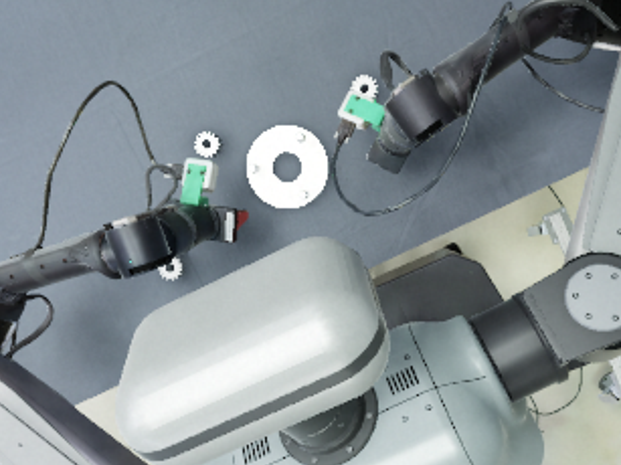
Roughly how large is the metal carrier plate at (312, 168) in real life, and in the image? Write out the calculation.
Physical size ≈ 13.5 cm
Edges: (287, 125), (287, 207)
Apparent size = 207 - 125 = 82 px
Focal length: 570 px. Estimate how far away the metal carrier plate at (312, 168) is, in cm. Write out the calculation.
Depth = focal length × physical size / apparent size = 570 × 13.5 / 82 = 93.8 cm
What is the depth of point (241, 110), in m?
0.953
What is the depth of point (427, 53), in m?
0.926
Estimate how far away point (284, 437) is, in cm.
49.6
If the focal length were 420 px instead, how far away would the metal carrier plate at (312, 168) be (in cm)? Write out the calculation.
Depth = focal length × physical size / apparent size = 420 × 13.5 / 82 = 69.1 cm
